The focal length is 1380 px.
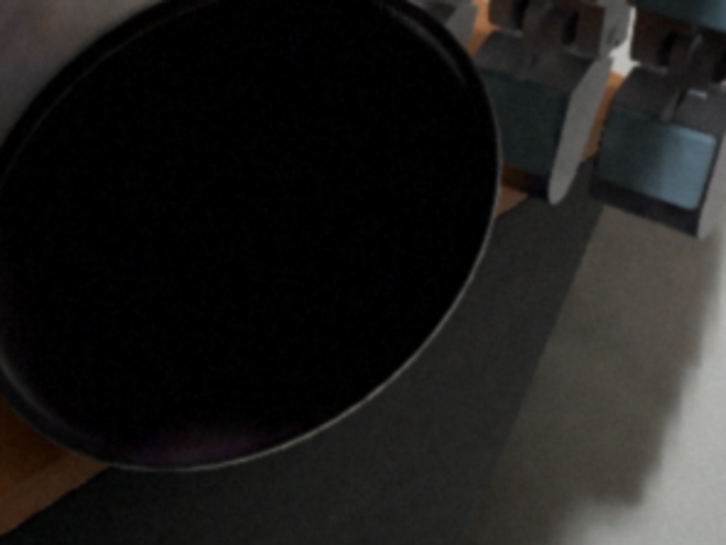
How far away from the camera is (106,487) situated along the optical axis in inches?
9.94

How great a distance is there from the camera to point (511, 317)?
0.391 metres

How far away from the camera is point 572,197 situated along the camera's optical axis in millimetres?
375

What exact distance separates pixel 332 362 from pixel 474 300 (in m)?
0.111

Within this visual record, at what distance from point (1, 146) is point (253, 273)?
9.0cm

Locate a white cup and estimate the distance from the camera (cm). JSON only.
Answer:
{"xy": [170, 92], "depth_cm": 30.6}

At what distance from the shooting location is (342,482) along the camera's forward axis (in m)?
0.355

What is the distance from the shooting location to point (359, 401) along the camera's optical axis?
247 millimetres

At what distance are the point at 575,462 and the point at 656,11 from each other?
0.721 feet

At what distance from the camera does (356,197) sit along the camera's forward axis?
26.4 centimetres

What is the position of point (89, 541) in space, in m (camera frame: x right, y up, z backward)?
(-0.052, -0.051, -0.259)

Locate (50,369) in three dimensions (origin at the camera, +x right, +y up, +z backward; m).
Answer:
(-0.054, -0.017, -0.233)

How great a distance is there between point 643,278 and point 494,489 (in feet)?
0.366

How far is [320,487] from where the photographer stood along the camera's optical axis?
34.4cm

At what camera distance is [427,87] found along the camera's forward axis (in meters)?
0.236
